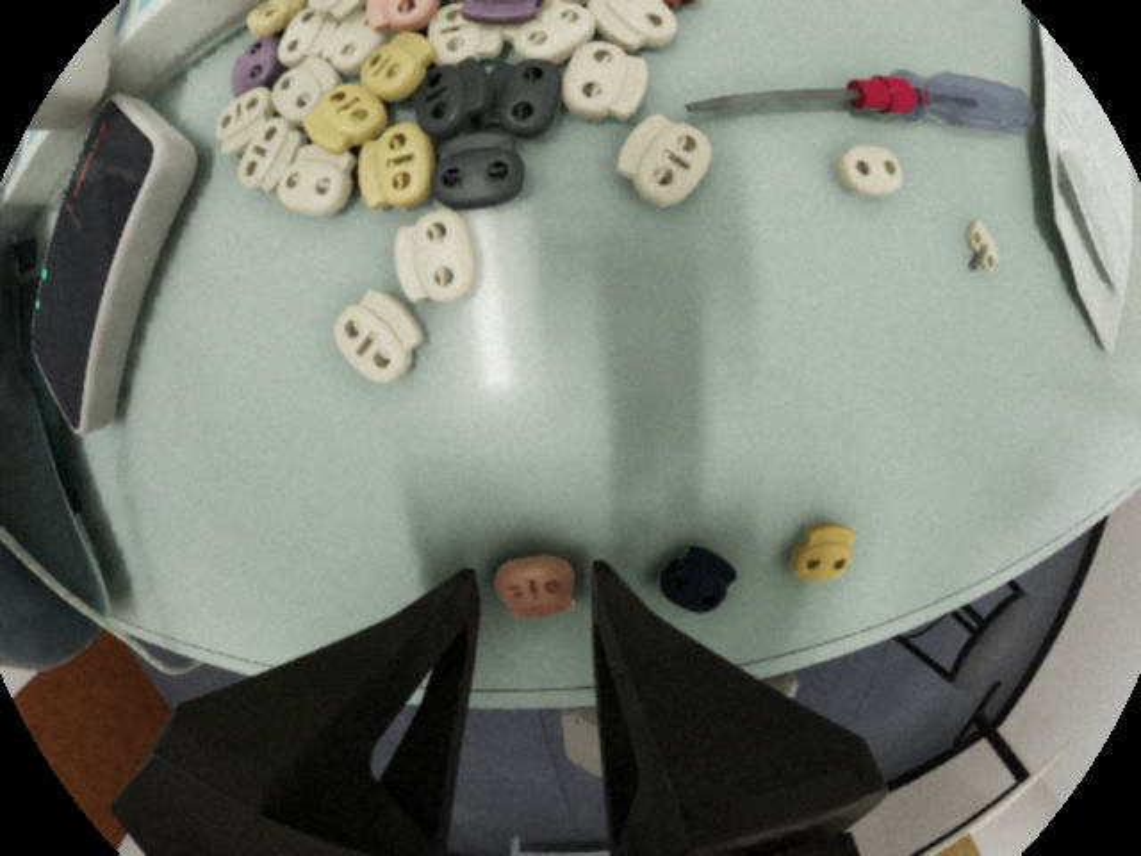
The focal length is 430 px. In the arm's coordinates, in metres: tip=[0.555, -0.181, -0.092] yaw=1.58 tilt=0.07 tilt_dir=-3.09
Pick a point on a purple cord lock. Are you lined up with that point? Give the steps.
Purple cord lock: pixel (266, 68)
Going straight down, the gripper lands at: (535, 577)
Gap right in the picture ~ -0.069 m
Gap up in the picture ~ 0.136 m
Picture right, in the arm's axes = (cos(yaw), sin(yaw)) = (cos(1.58), sin(1.58)) = (-0.009, 1.000)
Picture up, in the arm's axes = (-sin(yaw), cos(yaw)) = (-1.000, -0.009)
Move = gap right * picture right + gap up * picture up = -0.069 * (-0.009, 1.000) + 0.136 * (-1.000, -0.009) = (-0.135, -0.070) m
Target = tip + move = (0.555, -0.181) + (-0.135, -0.070) = (0.420, -0.251) m
Length of the move = sqrt((-0.135)**2 + (-0.070)**2) = 0.152 m
Lined up (within 0.02 m)? 0.152 >= 0.02, so no
